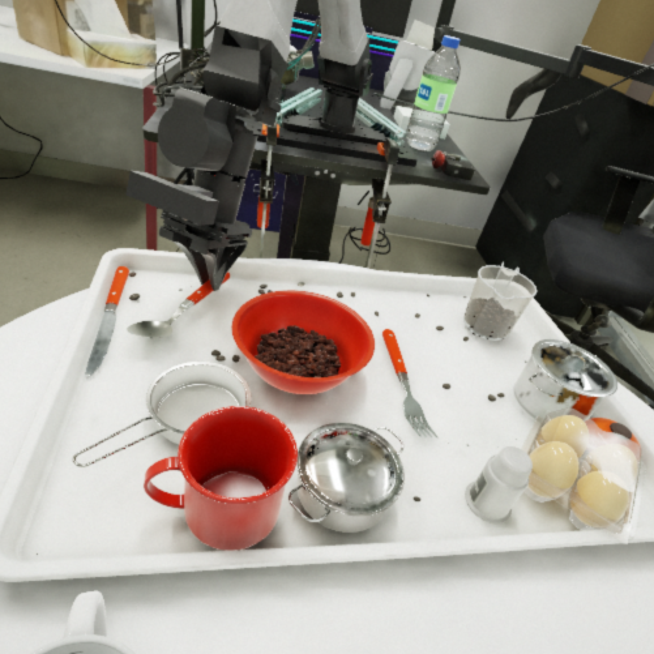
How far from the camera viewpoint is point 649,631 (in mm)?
401

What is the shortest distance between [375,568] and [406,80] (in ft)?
3.364

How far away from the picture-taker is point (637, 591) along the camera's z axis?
1.402 feet

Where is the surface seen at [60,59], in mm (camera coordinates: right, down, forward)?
(-829, -833, 1484)

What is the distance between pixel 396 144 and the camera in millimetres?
772

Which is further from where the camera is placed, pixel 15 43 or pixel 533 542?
pixel 15 43

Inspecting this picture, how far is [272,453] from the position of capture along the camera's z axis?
41.4 cm

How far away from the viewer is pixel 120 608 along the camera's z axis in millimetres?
343

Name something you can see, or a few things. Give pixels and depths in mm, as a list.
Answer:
- egg carton [598,465]: 436 mm
- red mug [255,474]: 442 mm
- red bowl [269,317]: 591 mm
- red handled spoon [142,330]: 550 mm

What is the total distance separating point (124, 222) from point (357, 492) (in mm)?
2130

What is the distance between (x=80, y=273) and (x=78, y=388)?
1543 mm

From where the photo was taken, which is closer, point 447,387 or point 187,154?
point 187,154

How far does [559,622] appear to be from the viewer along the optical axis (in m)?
0.393

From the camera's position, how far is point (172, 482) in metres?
0.424

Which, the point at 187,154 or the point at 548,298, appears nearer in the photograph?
the point at 187,154

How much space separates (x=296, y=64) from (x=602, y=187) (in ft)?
4.850

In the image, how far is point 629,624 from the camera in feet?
1.320

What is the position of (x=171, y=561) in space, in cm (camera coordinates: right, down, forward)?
(-11.3, 17.0, 34.4)
